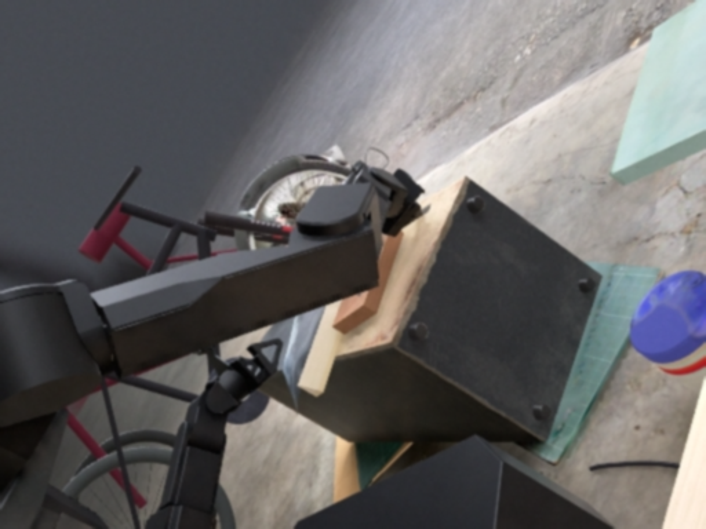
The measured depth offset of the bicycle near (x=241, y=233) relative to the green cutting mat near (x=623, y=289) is 1.0 m.
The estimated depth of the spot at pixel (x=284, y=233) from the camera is 2.3 m.
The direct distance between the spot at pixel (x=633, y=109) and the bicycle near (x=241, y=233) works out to 1.6 m.
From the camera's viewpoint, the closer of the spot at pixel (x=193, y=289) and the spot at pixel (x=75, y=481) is the spot at pixel (x=193, y=289).
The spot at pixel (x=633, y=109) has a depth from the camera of 0.8 m.
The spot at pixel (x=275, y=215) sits 2.6 m from the camera.
